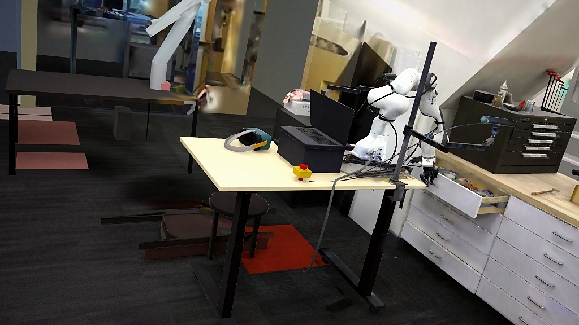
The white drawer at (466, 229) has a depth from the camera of 3.17 m.
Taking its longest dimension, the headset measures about 0.26 m.
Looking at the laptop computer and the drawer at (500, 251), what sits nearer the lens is the laptop computer.
